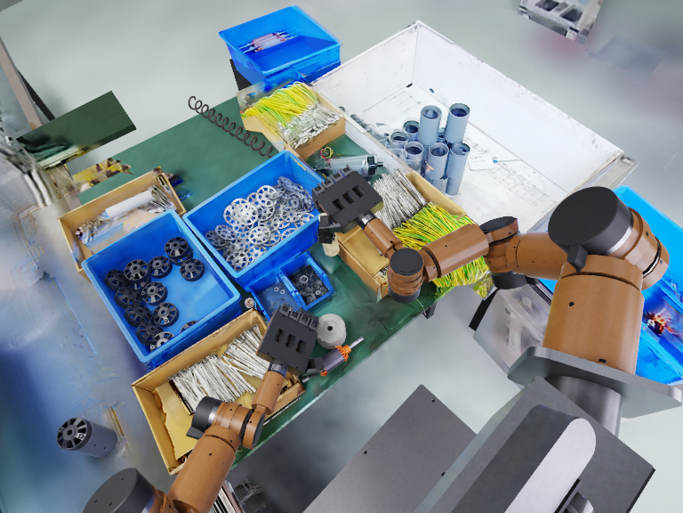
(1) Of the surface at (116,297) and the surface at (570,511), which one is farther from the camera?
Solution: the surface at (116,297)
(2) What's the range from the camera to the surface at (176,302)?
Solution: 4.4 feet
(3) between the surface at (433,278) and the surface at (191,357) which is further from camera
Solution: the surface at (191,357)
